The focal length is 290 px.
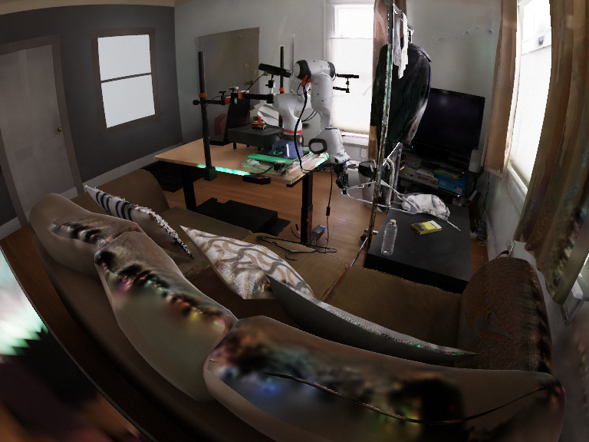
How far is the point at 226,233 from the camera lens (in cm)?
161.2

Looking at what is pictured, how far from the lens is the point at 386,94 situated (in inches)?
44.57

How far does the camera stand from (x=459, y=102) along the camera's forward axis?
2.320 meters

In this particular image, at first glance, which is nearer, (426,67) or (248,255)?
(248,255)

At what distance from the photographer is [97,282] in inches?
34.87

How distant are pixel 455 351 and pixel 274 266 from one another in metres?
0.659

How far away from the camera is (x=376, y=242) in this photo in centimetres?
153.8

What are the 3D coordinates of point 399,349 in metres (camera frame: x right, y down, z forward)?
(0.277, 0.340, 0.695)

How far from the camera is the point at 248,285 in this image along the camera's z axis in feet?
2.953

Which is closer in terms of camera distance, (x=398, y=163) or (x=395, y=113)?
(x=395, y=113)

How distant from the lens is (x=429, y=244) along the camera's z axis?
1.519 meters

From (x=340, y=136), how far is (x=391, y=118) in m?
0.515

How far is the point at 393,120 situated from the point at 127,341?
1.733 meters

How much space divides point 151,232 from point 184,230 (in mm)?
173

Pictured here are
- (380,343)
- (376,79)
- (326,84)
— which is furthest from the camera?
(376,79)

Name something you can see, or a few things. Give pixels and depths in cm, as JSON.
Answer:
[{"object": "white cloth", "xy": [399, 57], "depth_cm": 130.1}, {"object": "dark clothes hanger", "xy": [293, 251], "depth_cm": 141.4}, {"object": "metal rack", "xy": [385, 122], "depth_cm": 119.4}]

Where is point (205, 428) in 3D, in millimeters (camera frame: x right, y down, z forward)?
(-223, 523, 589)

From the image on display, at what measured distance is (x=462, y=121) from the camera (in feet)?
7.754
